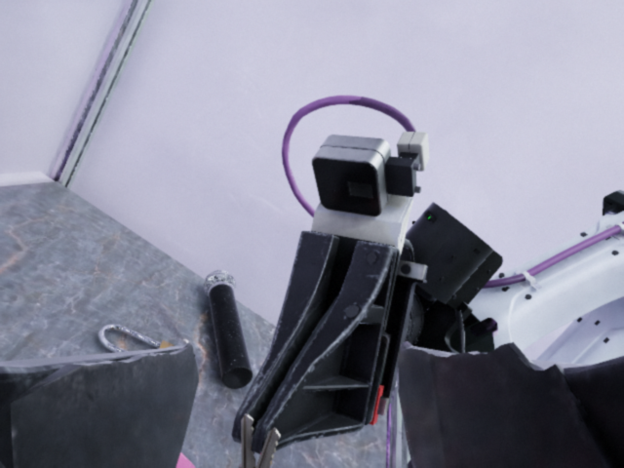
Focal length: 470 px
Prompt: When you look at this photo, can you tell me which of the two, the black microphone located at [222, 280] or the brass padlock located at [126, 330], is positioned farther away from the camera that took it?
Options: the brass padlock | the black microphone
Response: the black microphone

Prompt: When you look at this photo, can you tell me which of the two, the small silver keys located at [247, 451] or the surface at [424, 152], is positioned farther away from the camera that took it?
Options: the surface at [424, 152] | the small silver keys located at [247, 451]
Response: the surface at [424, 152]

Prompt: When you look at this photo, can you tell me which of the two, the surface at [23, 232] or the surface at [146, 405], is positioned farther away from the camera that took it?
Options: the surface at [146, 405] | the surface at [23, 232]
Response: the surface at [23, 232]

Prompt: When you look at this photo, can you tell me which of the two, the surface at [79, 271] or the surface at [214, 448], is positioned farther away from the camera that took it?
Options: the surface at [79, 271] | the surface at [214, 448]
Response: the surface at [79, 271]

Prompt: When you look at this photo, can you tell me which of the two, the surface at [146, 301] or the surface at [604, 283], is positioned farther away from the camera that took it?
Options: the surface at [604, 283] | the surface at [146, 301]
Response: the surface at [146, 301]

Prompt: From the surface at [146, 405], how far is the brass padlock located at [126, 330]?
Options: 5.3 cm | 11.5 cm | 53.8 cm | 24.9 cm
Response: 53.8 cm

